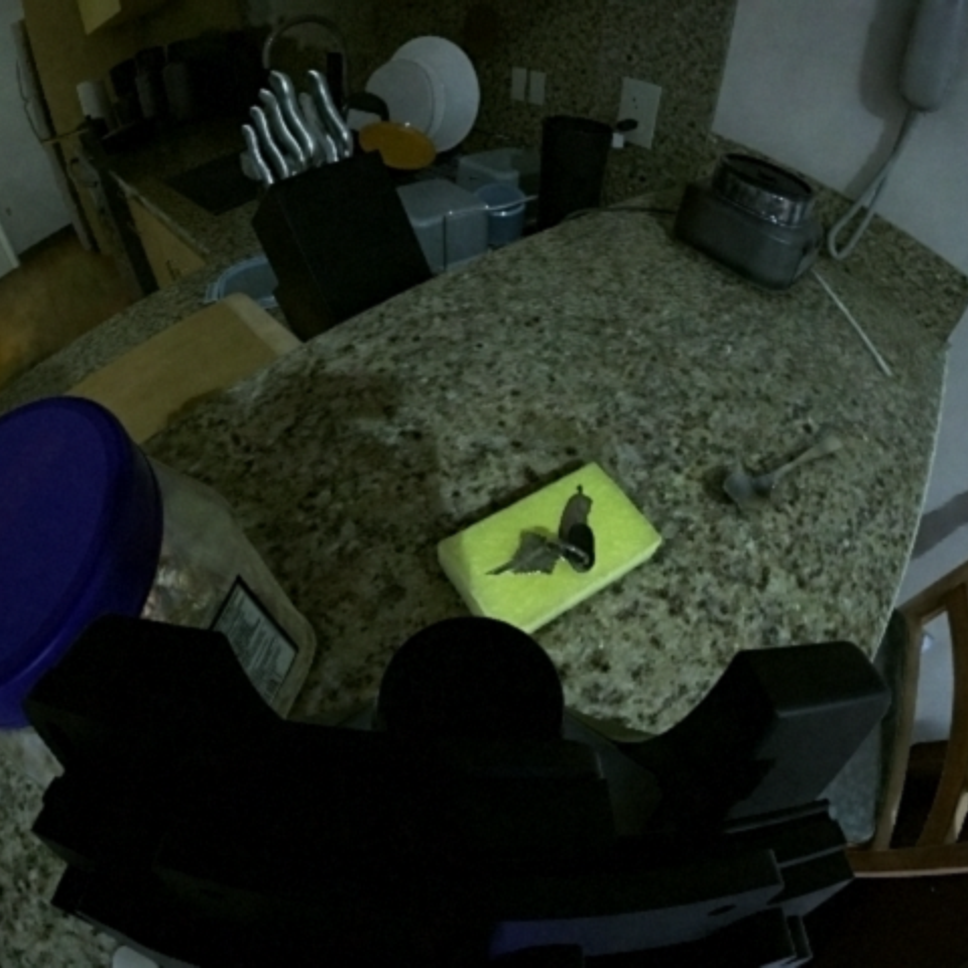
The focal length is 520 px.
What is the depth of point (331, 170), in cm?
44.6
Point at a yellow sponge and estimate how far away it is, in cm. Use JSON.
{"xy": [628, 547], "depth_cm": 28.7}
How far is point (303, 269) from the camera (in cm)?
46.9
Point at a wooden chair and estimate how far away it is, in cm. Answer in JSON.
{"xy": [862, 823], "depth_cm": 43.6}
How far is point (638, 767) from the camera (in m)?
0.07
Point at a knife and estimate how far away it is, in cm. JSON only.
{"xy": [343, 150], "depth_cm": 44.6}
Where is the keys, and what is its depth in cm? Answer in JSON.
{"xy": [579, 543], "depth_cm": 28.3}
